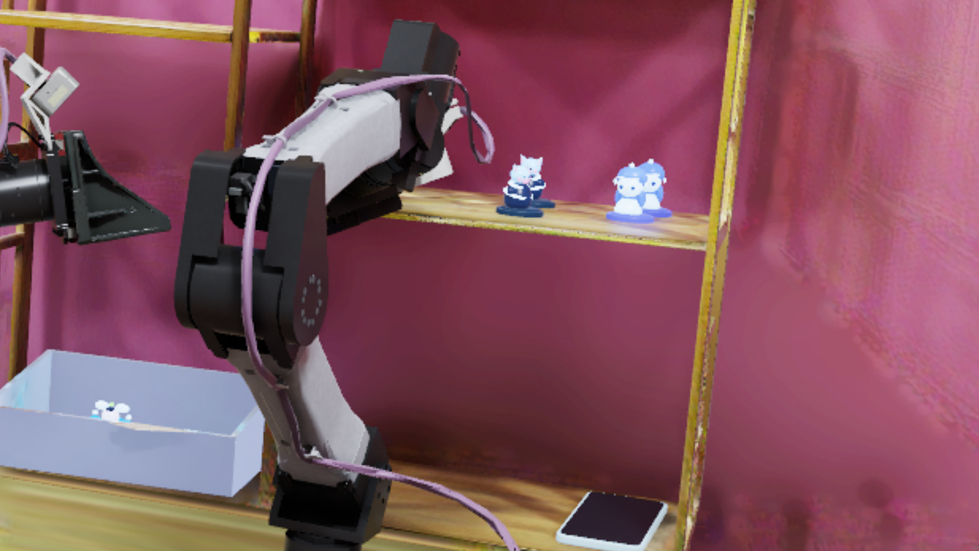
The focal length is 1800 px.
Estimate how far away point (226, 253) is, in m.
1.243
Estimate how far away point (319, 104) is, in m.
1.347
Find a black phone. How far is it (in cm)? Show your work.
Position in the image: (600, 527)
Edges: (569, 515), (656, 529)
Size in pixels = √((656 - 569)² + (529 - 515)²) = 88 px
Actual size ≈ 8.4 cm
Distance = focal length · actual size / size in pixels = 1800 · 8.4 / 88 = 171.8 cm
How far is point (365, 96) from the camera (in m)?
1.371
